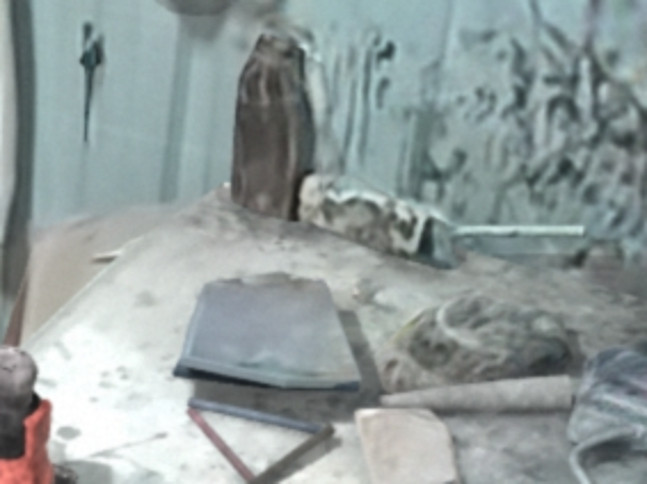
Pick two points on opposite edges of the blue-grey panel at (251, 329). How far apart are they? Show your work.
Physical size ≈ 13.0 cm
Edges: (187, 326), (345, 334)
Apparent size = sqrt((345 - 187)^2 + (334 - 326)^2) = 158 px
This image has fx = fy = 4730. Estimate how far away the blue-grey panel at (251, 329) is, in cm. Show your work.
Distance from the camera = focal length * physical size / apparent size = 4730 * 13.0 / 158 = 389.2 cm
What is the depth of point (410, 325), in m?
3.86
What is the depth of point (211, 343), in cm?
376.7
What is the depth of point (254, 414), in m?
3.76
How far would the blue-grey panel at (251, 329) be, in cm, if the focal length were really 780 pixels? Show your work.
Distance from the camera = focal length * physical size / apparent size = 780 * 13.0 / 158 = 64.2 cm
